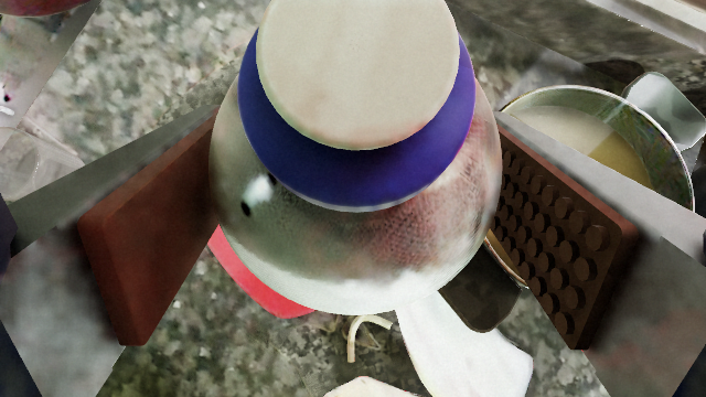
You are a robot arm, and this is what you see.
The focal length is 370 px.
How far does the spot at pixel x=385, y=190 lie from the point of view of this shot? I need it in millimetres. About 37 millimetres
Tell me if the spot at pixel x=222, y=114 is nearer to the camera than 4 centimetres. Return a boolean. False
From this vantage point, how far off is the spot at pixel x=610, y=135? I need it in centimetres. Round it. About 37 centimetres
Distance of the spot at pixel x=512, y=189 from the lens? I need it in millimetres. About 68 millimetres
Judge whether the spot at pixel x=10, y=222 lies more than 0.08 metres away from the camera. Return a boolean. False
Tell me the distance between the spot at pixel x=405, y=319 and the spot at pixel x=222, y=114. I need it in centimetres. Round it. About 30 centimetres
